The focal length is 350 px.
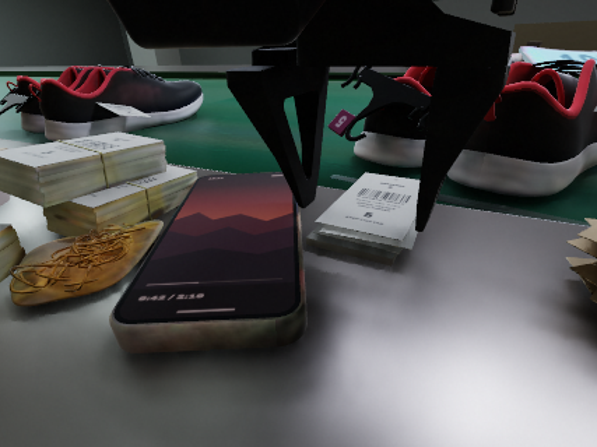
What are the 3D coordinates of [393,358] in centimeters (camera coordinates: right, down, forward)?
(3.3, 4.7, 12.1)

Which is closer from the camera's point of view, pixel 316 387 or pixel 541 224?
pixel 316 387

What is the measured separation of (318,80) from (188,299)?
12.7 cm

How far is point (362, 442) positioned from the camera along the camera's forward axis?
0.10 m

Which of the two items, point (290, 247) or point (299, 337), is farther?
point (290, 247)

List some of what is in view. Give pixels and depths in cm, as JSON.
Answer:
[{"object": "white tag", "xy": [360, 208], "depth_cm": 19.6}, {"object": "smartphone", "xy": [252, 274], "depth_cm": 14.2}]

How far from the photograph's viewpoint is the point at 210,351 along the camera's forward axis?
0.13 metres

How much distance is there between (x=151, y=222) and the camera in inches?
7.99

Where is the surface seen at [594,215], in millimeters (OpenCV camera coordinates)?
(206, -5, 246)

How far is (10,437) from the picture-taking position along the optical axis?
0.10 meters

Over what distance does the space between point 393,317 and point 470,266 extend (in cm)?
5.5

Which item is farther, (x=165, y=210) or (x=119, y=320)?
(x=165, y=210)

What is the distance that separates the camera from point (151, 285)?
0.454 feet

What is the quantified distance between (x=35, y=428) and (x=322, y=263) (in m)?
0.12

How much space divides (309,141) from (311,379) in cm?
12.2

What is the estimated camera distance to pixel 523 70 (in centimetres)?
33.0

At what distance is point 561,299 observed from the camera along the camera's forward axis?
0.472 feet

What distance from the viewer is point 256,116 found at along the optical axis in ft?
0.51
